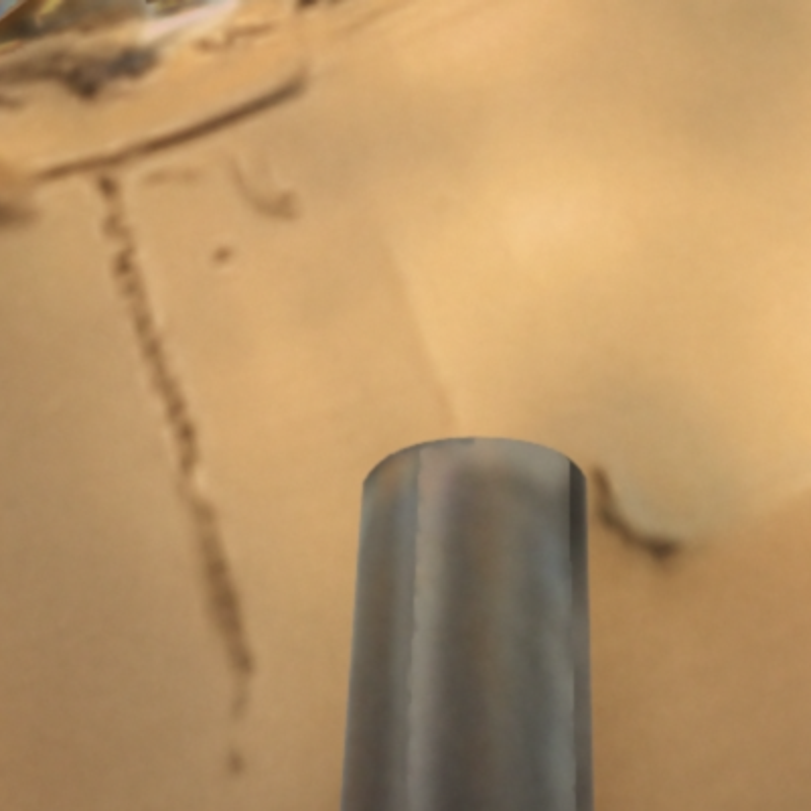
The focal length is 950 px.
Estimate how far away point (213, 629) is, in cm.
18.5
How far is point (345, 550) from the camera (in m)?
0.191
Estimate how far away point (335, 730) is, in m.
0.176
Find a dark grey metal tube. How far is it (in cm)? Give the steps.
Pixel: (457, 678)
Opposite edges: (353, 623), (589, 623)
Apparent size = 589 − 353 = 236 px
Real size ≈ 2.4 cm
Depth = focal length × real size / apparent size = 950 × 2.4 / 236 = 9.7 cm
